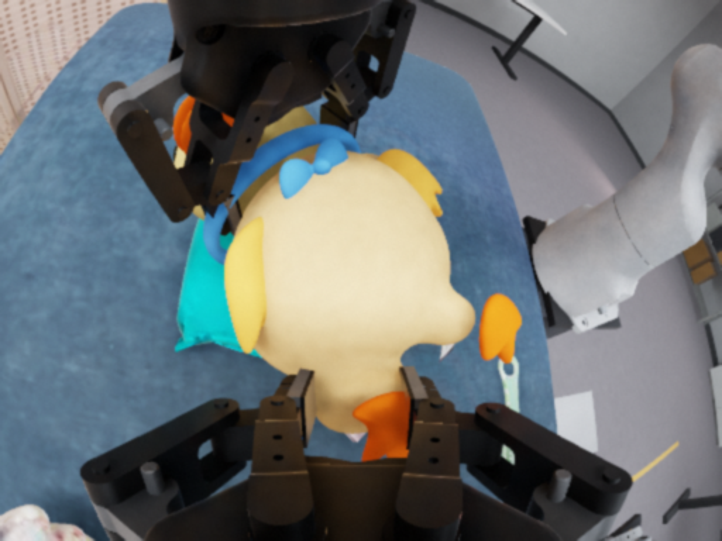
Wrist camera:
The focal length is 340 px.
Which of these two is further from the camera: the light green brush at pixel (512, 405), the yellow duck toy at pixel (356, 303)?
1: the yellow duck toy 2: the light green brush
2
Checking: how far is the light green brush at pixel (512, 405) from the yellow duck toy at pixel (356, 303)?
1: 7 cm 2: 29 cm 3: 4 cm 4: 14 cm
2
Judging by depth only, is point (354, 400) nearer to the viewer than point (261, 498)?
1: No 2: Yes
1
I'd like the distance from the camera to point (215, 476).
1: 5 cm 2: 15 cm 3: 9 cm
3
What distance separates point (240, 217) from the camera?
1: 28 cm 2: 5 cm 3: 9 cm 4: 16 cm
4
